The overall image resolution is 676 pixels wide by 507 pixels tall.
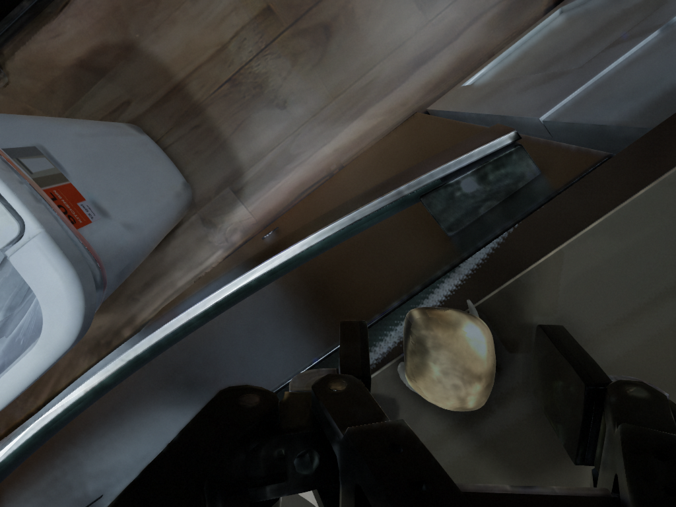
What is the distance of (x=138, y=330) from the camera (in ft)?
3.859

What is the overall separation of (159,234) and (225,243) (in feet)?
0.861

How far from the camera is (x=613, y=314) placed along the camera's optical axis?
6.75 inches

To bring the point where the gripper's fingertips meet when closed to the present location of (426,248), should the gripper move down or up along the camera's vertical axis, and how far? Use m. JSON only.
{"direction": "up", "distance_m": 0.031}

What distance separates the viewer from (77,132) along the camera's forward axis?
0.802 m

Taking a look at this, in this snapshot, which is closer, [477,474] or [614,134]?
[477,474]

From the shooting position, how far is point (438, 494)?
8.1 centimetres

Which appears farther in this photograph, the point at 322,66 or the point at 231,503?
the point at 322,66

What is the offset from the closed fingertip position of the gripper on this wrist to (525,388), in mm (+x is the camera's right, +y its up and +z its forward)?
(28, -15, 12)

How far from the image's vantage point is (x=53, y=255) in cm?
53.9

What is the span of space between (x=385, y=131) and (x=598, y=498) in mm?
1000

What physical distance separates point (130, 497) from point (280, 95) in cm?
101.5

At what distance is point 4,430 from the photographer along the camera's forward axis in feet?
4.109

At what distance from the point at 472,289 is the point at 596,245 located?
1.57 inches

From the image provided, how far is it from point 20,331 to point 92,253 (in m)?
0.127

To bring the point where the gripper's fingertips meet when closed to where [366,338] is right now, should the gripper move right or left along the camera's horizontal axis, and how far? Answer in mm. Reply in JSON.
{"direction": "left", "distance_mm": 26}

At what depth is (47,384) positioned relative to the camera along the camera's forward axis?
3.995 feet

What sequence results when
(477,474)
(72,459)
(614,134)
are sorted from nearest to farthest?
(477,474)
(614,134)
(72,459)

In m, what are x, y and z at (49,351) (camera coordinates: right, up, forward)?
(-0.293, -0.100, 0.561)

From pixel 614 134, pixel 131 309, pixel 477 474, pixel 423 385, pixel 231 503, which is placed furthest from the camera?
pixel 131 309

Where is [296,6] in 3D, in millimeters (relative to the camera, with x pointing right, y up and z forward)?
(-76, 446, 998)

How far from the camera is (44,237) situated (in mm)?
538

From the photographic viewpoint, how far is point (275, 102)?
3.424ft

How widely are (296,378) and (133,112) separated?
1044 mm

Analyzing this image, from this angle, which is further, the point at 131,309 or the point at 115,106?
the point at 131,309

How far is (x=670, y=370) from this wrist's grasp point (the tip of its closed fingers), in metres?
0.074

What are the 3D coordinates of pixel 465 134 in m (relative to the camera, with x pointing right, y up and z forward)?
(0.109, 0.102, 0.474)
